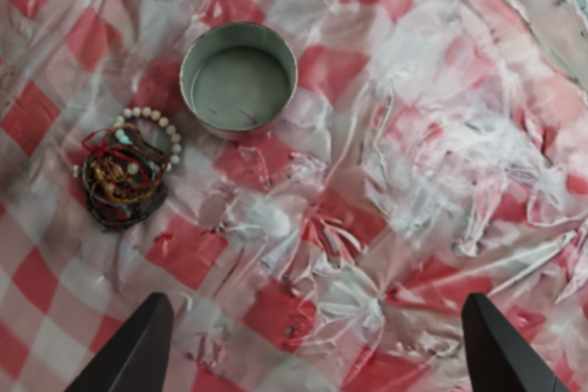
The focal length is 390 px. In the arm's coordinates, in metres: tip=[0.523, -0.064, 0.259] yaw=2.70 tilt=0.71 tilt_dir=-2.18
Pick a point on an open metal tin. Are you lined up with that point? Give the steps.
Open metal tin: pixel (260, 80)
Where the gripper would land if lowered vertically: (278, 238)
Error right in the picture ≈ -0.019 m
Error up in the picture ≈ 0.153 m
Picture right, in the arm's axes = (cos(yaw), sin(yaw)) = (cos(2.70), sin(2.70)) = (-0.904, 0.427)
Picture up, in the arm's axes = (-sin(yaw), cos(yaw)) = (-0.427, -0.904)
Move = error right · picture right + error up · picture up = -0.019 · (-0.904, 0.427) + 0.153 · (-0.427, -0.904) = (-0.048, -0.146) m
Target = tip + move = (0.523, -0.064) + (-0.048, -0.146) = (0.475, -0.210) m
Distance to move = √((-0.048)² + (-0.146)²) = 0.154 m
Lined up (within 0.02 m)? 0.154 ≥ 0.02, so no
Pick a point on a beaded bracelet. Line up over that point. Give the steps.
Beaded bracelet: pixel (170, 128)
Where the gripper would land if lowered vertically: (278, 238)
Error right in the picture ≈ -0.102 m
Error up in the picture ≈ 0.102 m
Picture right, in the arm's axes = (cos(yaw), sin(yaw)) = (cos(2.70), sin(2.70)) = (-0.904, 0.427)
Picture up, in the arm's axes = (-sin(yaw), cos(yaw)) = (-0.427, -0.904)
Move = error right · picture right + error up · picture up = -0.102 · (-0.904, 0.427) + 0.102 · (-0.427, -0.904) = (0.049, -0.136) m
Target = tip + move = (0.523, -0.064) + (0.049, -0.136) = (0.572, -0.200) m
Distance to move = √(0.049² + (-0.136)²) = 0.145 m
Already lined up (within 0.02 m)? 0.145 ≥ 0.02, so no
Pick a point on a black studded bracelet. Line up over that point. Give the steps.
Black studded bracelet: pixel (162, 186)
Where the gripper would land if lowered vertically: (278, 238)
Error right in the picture ≈ -0.108 m
Error up in the picture ≈ 0.048 m
Picture right, in the arm's axes = (cos(yaw), sin(yaw)) = (cos(2.70), sin(2.70)) = (-0.904, 0.427)
Picture up, in the arm's axes = (-sin(yaw), cos(yaw)) = (-0.427, -0.904)
Move = error right · picture right + error up · picture up = -0.108 · (-0.904, 0.427) + 0.048 · (-0.427, -0.904) = (0.077, -0.090) m
Target = tip + move = (0.523, -0.064) + (0.077, -0.090) = (0.600, -0.154) m
Distance to move = √(0.077² + (-0.090)²) = 0.118 m
Already lined up (within 0.02 m)? 0.118 ≥ 0.02, so no
